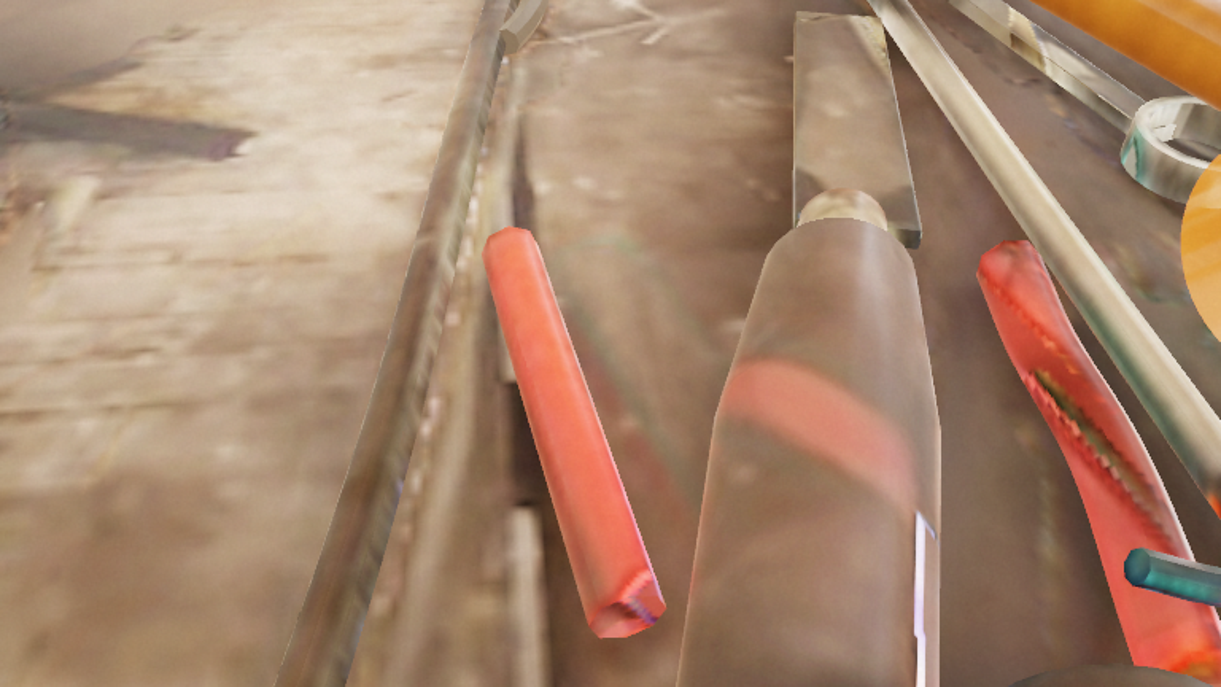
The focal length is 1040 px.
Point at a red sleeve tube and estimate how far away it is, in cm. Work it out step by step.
Pixel: (585, 490)
Endpoints: (535, 442), (599, 420)
Span in pixels = √((599 − 535)² + (442 − 420)²) = 68 px
True span ≈ 1.0 cm
Distance from the camera = focal length × true span / span in pixels = 1040 × 1.0 / 68 = 15.3 cm
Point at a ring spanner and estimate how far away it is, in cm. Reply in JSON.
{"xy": [992, 15], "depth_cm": 27.4}
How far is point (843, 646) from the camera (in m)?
0.11
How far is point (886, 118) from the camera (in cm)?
22.6
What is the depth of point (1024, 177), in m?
0.21
